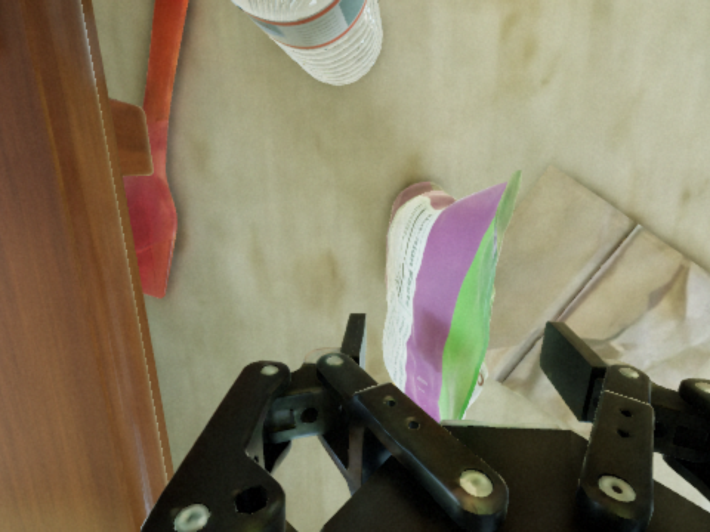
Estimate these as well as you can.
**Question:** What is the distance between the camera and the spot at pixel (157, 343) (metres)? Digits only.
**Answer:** 0.36

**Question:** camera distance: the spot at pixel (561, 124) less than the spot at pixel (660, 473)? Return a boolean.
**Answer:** true

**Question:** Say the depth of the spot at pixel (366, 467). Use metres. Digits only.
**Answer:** 0.10

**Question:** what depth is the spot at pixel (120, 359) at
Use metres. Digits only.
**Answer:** 0.20

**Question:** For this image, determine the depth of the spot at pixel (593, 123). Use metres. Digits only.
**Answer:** 0.27

